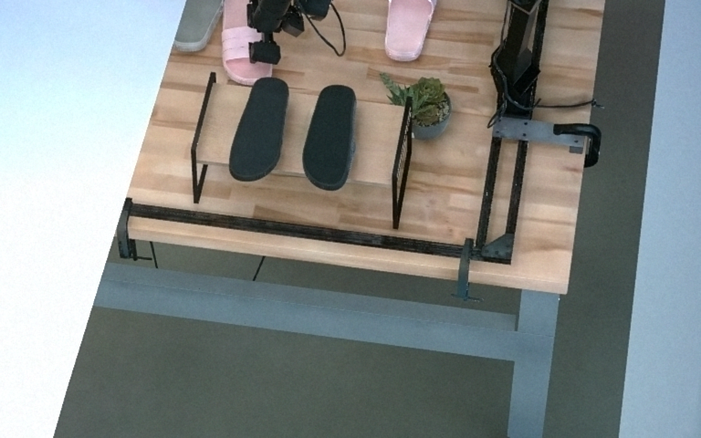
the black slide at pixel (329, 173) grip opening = 0.09 m
